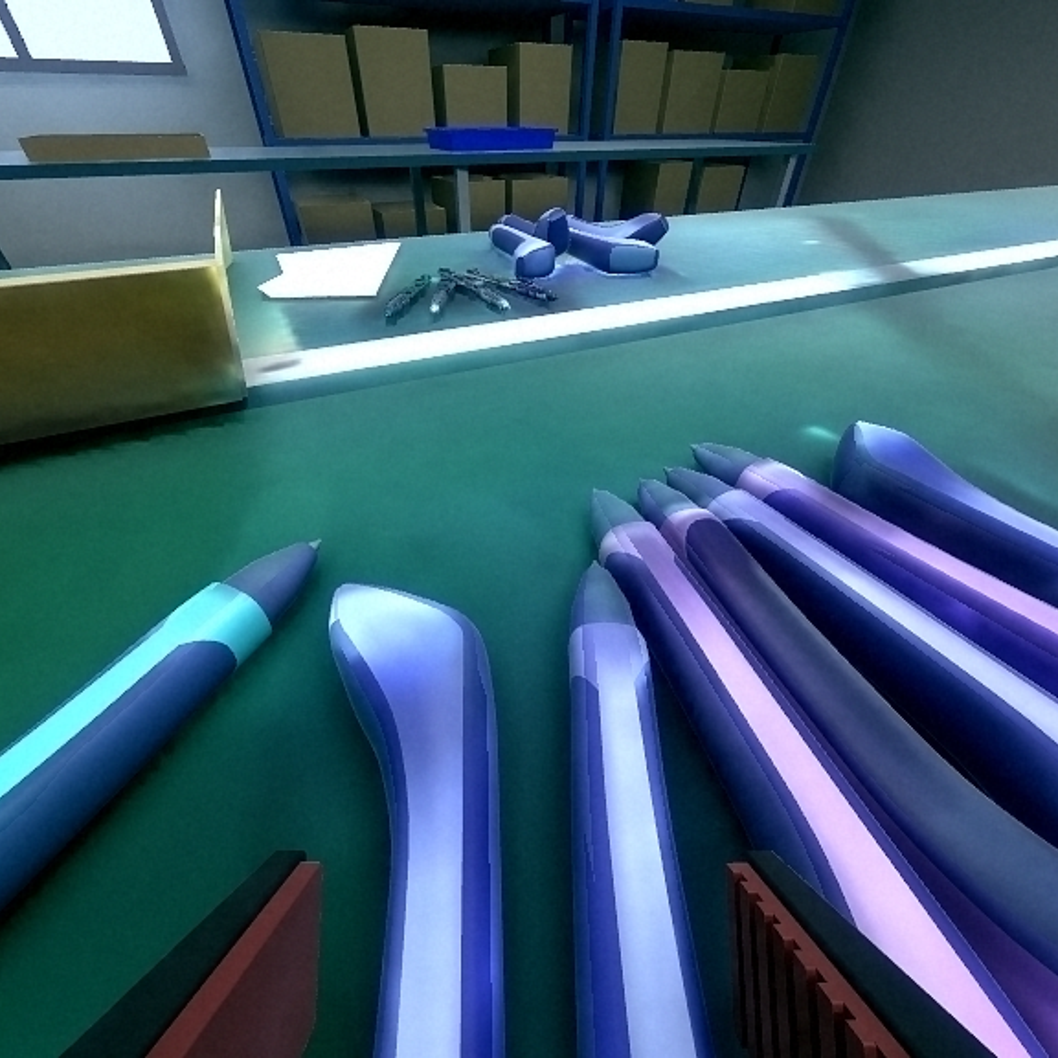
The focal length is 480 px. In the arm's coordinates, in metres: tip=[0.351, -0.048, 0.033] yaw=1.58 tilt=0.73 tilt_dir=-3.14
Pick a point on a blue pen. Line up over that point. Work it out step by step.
Blue pen: pixel (96, 741)
Going straight down, the gripper lands at: (522, 957)
Gap right in the picture ~ -0.086 m
Gap up in the picture ~ 0.031 m
Picture right, in the arm's axes = (cos(yaw), sin(yaw)) = (cos(1.58), sin(1.58)) = (-0.009, 1.000)
Picture up, in the arm's axes = (-sin(yaw), cos(yaw)) = (-1.000, -0.009)
Move = gap right * picture right + gap up * picture up = -0.086 * (-0.009, 1.000) + 0.031 * (-1.000, -0.009) = (-0.030, -0.086) m
Target = tip + move = (0.351, -0.048) + (-0.030, -0.086) = (0.321, -0.134) m
Distance to move = sqrt((-0.030)**2 + (-0.086)**2) = 0.091 m
Lined up already (within 0.02 m)? 0.091 >= 0.02, so no
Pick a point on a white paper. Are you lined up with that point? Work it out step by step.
White paper: pixel (360, 270)
Going straight down, the gripper lands at: (522, 957)
Gap right in the picture ~ -0.128 m
Gap up in the picture ~ 0.419 m
Picture right, in the arm's axes = (cos(yaw), sin(yaw)) = (cos(1.58), sin(1.58)) = (-0.009, 1.000)
Picture up, in the arm's axes = (-sin(yaw), cos(yaw)) = (-1.000, -0.009)
Move = gap right * picture right + gap up * picture up = -0.128 * (-0.009, 1.000) + 0.419 * (-1.000, -0.009) = (-0.418, -0.132) m
Target = tip + move = (0.351, -0.048) + (-0.418, -0.132) = (-0.067, -0.180) m
Distance to move = sqrt((-0.418)**2 + (-0.132)**2) = 0.438 m
Lined up (within 0.02 m)? 0.438 >= 0.02, so no
